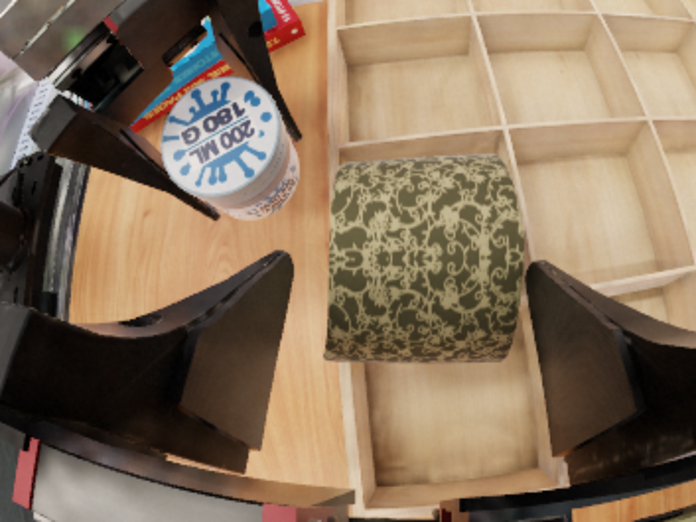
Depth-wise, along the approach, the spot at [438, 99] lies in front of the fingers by 197 mm.
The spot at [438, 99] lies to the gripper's right.
